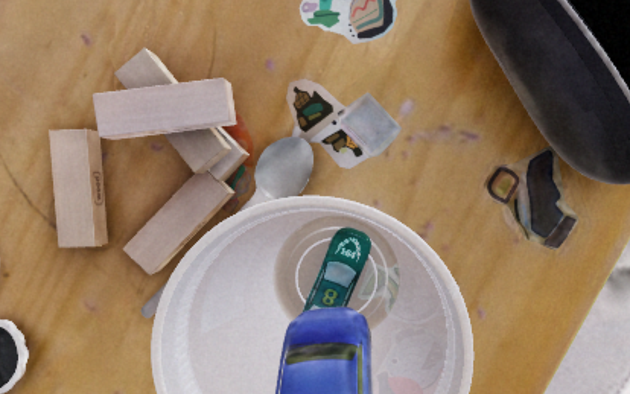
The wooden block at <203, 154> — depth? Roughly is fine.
11 inches
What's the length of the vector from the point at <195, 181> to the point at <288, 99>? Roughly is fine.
3 inches
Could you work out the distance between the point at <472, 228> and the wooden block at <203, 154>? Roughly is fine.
7 inches
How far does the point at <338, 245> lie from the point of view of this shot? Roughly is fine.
11 inches
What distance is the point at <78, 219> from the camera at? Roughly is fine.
12 inches
